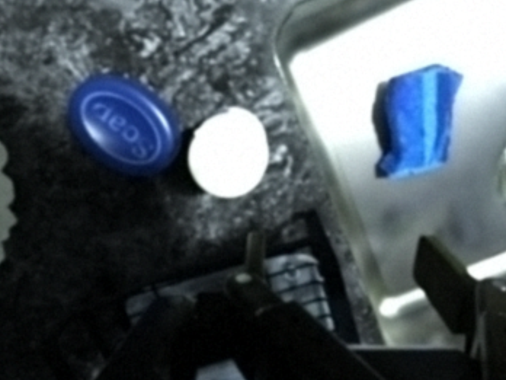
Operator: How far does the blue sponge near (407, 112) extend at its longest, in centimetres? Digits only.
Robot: 11.4
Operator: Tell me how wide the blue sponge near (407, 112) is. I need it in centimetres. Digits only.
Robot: 7.1
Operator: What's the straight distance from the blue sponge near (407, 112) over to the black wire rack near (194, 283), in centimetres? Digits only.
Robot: 27.3
